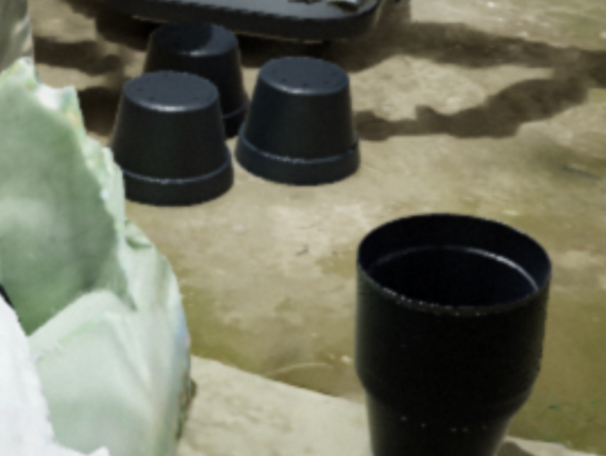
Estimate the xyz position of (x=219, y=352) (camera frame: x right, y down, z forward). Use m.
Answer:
(-0.114, 0.169, 1.857)

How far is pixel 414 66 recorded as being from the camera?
2748 mm

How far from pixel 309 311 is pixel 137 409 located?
16.71 inches

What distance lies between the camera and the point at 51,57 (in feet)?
8.775

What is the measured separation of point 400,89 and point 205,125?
0.609 m

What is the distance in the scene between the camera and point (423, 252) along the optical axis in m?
1.671

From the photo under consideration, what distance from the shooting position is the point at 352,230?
2176 millimetres

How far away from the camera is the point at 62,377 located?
1528 millimetres

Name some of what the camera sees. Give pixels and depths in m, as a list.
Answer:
- black plastic pot [153,162]: 2.174 m

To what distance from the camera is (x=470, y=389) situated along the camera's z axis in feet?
4.995

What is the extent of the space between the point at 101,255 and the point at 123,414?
0.689 ft

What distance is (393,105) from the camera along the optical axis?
260.6cm

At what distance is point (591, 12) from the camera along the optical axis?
121.41 inches

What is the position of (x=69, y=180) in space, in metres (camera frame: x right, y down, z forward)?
(-0.283, -0.058, 1.655)
